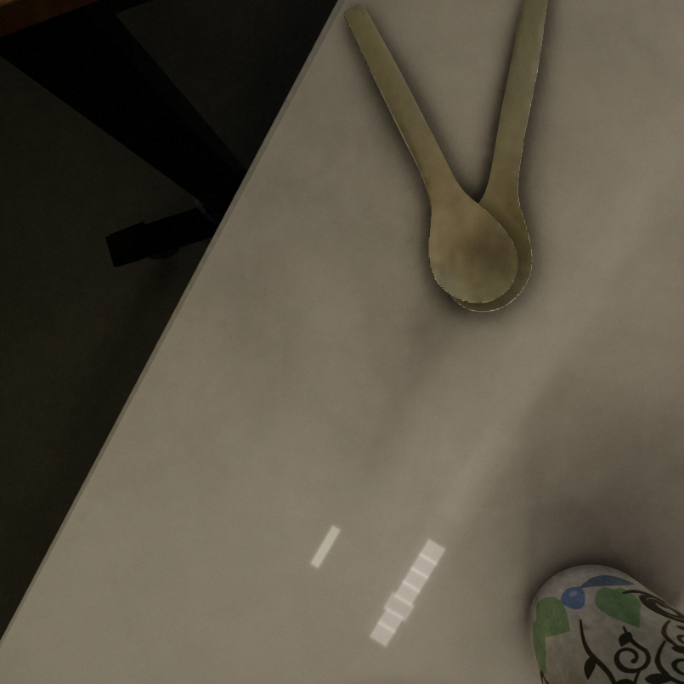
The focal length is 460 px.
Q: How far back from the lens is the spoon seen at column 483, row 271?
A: 20.1 cm
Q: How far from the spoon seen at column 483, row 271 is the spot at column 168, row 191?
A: 111.6 cm
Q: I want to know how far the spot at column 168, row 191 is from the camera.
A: 115.2 cm
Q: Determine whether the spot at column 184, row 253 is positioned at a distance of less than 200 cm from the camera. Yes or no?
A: yes
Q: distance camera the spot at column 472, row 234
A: 20.5 cm
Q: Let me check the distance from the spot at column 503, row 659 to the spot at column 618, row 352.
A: 15.5 cm
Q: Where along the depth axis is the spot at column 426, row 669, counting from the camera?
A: 21.3 cm
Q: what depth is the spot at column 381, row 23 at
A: 21.6 cm
